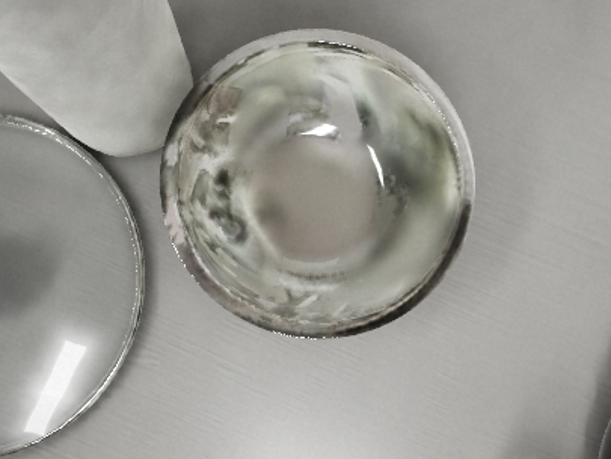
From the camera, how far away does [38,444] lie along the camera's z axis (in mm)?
444

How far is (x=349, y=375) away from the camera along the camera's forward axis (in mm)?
462

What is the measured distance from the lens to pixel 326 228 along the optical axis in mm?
475

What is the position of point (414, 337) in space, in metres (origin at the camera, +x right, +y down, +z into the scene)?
(0.078, 0.079, 0.469)

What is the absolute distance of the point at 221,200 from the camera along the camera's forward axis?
462 millimetres

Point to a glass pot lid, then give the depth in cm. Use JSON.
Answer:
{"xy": [30, 296], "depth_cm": 43.0}

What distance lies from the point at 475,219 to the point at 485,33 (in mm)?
147

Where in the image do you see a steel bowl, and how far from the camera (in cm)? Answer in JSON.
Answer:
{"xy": [349, 237], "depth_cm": 47.5}

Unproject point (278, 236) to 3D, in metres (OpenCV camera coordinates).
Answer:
(-0.021, 0.005, 0.472)

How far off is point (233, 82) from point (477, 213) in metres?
0.20

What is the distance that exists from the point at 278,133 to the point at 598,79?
252 millimetres

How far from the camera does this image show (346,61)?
1.421 ft

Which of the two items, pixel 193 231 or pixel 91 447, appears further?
pixel 91 447

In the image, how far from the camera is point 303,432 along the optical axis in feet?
1.49

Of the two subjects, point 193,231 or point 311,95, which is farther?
point 311,95

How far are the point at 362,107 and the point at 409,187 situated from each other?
67 mm

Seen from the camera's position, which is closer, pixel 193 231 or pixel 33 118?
pixel 193 231

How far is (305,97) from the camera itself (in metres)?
0.47

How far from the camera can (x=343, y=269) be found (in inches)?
18.40
